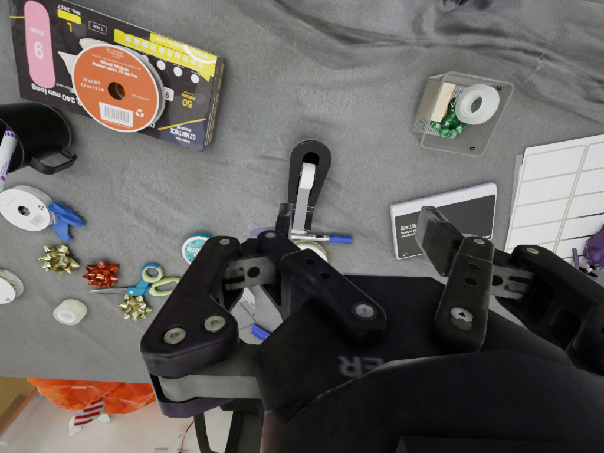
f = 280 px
Operator: What's the depth of the spot at x=268, y=371 in this frame?
A. 4.0 in B. 2.6 in C. 9.1 in D. 6.0 in
Robot: B
Operator: Nearer to camera: the clear box at x=427, y=135, or the orange-red ribbon spool at x=118, y=115?
A. the clear box B. the orange-red ribbon spool
Robot: B
Operator: Is the spot at x=485, y=115 less than 8 in away from where the picture was taken?
A. Yes B. No
Robot: B
Operator: How far does the camera sit from the spot at x=207, y=114?
A. 30.2 in B. 58.3 in C. 8.1 in D. 15.7 in
Robot: D
Operator: Which sits further from the lens, the spot at x=198, y=194 or the spot at x=431, y=272?
A. the spot at x=198, y=194 B. the spot at x=431, y=272
Robot: B
